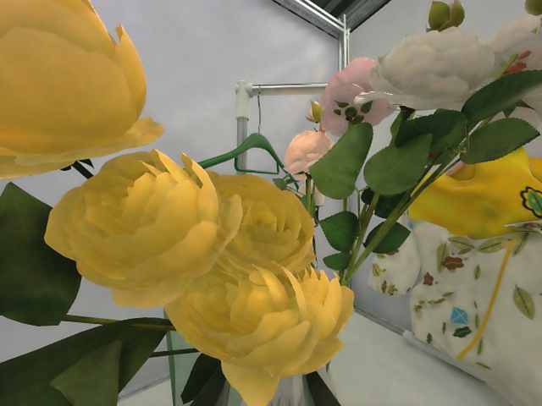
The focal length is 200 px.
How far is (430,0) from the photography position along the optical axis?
1.685ft

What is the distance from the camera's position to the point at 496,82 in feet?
0.312

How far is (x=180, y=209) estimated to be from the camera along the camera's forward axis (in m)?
0.048

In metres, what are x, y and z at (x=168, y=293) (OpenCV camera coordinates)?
(-0.036, 0.032, 0.070)

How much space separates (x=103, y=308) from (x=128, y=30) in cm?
54.8

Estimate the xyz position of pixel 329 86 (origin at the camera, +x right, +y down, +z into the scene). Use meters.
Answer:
(0.058, -0.117, 0.202)

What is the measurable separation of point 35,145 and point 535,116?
25.5cm

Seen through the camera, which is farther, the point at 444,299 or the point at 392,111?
the point at 444,299

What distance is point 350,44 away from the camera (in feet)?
2.327

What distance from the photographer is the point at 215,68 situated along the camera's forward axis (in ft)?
1.632

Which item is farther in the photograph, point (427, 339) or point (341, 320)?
point (427, 339)

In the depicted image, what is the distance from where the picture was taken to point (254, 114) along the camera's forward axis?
556 millimetres

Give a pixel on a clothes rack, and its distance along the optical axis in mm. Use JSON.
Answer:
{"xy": [242, 97], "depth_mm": 333}

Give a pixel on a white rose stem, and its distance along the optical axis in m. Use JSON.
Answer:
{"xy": [476, 96], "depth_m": 0.103}

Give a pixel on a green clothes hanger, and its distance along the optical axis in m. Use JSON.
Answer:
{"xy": [245, 146], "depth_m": 0.294}

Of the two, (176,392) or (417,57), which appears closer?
(417,57)

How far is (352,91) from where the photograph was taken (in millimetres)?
183

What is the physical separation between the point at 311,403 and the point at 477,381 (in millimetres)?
549

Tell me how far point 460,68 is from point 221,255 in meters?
0.142

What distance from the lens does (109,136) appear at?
49mm
